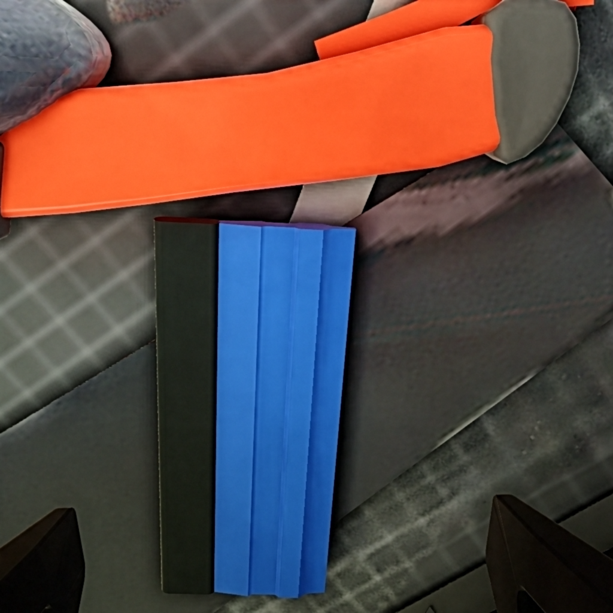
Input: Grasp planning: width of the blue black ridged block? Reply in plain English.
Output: The real width of the blue black ridged block is roughly 4.2 centimeters.
